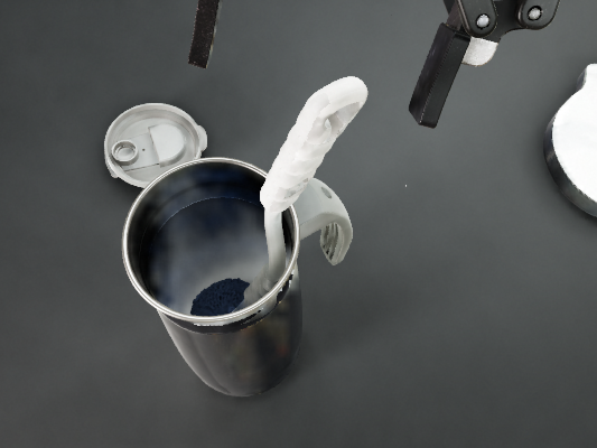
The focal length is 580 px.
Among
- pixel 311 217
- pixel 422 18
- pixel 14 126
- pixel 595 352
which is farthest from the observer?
pixel 422 18

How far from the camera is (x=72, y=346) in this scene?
0.480 metres

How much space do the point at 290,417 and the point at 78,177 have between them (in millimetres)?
289

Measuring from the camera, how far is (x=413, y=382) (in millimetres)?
474

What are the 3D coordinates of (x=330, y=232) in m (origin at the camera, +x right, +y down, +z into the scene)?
(0.021, 0.005, 0.376)

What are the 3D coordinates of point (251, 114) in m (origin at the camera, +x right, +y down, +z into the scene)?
(-0.046, -0.107, 0.571)

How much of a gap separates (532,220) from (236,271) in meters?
0.274

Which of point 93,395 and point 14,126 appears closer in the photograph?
point 93,395

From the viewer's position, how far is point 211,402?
0.465m

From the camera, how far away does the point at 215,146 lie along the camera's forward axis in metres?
0.557

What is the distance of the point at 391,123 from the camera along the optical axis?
1.870ft

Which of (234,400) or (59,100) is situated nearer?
(234,400)

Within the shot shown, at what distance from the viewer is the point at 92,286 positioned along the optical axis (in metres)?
0.501

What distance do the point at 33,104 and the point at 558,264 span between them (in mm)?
515

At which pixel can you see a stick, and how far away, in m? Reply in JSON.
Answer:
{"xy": [305, 137], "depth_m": 0.195}

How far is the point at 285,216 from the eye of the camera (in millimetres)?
297

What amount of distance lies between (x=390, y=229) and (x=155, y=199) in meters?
0.282

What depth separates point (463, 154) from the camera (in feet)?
1.832
